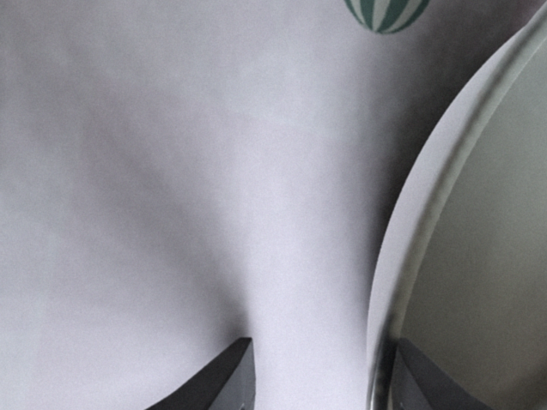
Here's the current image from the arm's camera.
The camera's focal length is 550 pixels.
Question: Is the gripper pointing at point (299,393) tightly enough, meaning within 48 mm?
Answer: Yes

Question: Which side of the fingers is point (363,235) on, and how far over in mm? Digits only. Positive means right.
Answer: 10

Question: Point (363,235): how far in front of the fingers, along the direction the hand points in mm? Digits only.
Answer: 23

Question: What's the tool-frame vertical offset between the gripper's line and point (363,235) in mm? Digits only. Count down as positive.
Answer: -19

Question: How far is point (299,393) beyond where the jaws currently end, along the gripper axis in mm? Digits only.
Answer: 11

